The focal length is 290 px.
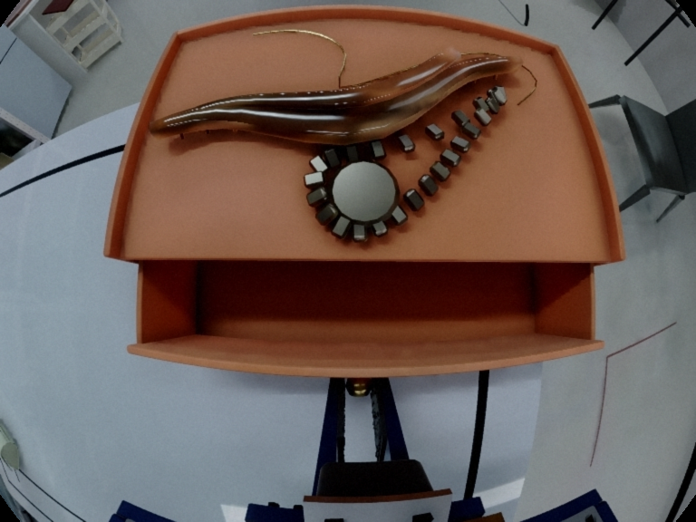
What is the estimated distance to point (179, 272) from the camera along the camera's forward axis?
0.15 m

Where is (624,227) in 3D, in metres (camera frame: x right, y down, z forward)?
(1.415, -0.174, 0.985)

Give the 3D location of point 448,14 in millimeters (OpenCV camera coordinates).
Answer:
(57, -139, 114)

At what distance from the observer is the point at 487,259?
0.338ft

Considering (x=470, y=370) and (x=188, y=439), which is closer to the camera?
(x=470, y=370)

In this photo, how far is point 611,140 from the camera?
1.06 metres

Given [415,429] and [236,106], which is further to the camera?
[415,429]

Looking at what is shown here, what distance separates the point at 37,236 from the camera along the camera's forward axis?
0.18 m

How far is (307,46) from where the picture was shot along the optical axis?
118mm

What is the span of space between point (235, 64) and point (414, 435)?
0.802 ft

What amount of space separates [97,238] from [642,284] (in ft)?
6.32

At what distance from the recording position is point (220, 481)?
0.517ft

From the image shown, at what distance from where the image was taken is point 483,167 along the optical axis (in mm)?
108

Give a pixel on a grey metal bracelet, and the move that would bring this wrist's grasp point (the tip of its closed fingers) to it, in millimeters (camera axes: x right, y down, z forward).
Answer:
[353, 204], offset (-4, -85, -52)

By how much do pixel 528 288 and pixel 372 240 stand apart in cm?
13.3

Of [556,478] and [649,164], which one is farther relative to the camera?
[556,478]

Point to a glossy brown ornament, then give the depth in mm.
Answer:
(405, 90), 92 mm

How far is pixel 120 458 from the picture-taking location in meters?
0.16

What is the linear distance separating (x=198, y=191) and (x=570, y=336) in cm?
20.3

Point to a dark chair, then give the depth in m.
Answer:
(652, 152), 0.656 m
